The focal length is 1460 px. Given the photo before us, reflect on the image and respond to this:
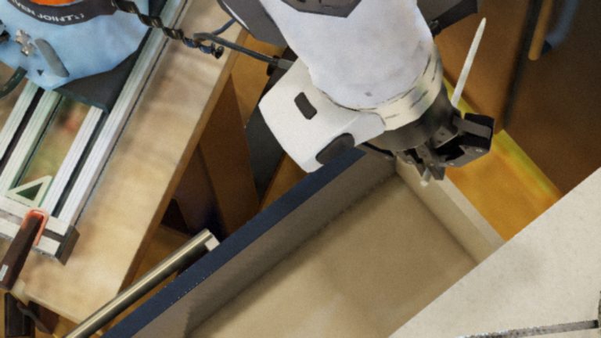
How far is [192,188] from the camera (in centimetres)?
193.5

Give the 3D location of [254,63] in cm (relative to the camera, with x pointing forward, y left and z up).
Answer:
(240.3, 7.6, 17.4)

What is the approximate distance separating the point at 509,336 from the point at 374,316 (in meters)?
0.31

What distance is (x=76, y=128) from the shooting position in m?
1.58

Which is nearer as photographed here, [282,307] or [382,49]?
[382,49]

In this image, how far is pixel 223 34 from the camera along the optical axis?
161.2cm

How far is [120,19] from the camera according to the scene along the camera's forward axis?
1494mm

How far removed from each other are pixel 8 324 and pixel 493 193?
0.96m

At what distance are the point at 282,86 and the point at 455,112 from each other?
0.14 m

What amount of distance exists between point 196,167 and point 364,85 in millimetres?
874

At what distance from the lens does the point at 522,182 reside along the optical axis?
7.601 feet

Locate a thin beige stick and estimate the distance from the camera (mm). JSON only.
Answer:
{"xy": [480, 29], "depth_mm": 1308}

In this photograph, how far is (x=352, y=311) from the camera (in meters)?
1.50

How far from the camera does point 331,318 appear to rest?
150.2 cm

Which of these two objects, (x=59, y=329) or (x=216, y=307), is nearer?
(x=216, y=307)

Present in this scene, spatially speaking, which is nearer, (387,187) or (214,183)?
(387,187)

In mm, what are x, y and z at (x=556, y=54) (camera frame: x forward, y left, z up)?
(1856, -326, 146)

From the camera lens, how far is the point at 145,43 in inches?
61.86
